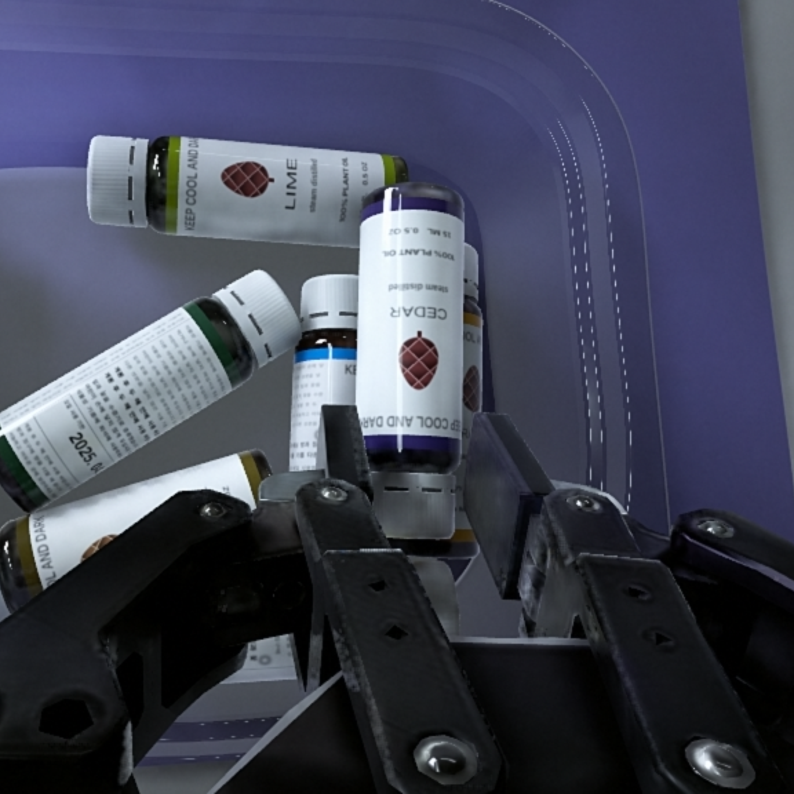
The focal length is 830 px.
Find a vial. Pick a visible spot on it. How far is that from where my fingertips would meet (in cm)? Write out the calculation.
Where the fingertips would meet: at (409, 450), depth ≈ 17.7 cm
Vial: at (408, 225), depth ≈ 18.0 cm
Ahead = object depth - fingertip depth = 18.0 - 17.7 = 0.3 cm
Right of the fingertips ≈ 0.0 cm
Down from the fingertips ≈ -4.9 cm
Total distance = √(ahead² + right² + down²) = √(0.3² + 0.0² + (-4.9)²) = 4.9 cm
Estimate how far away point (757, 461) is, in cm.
23.7
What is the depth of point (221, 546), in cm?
11.8
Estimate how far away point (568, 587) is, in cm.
11.3
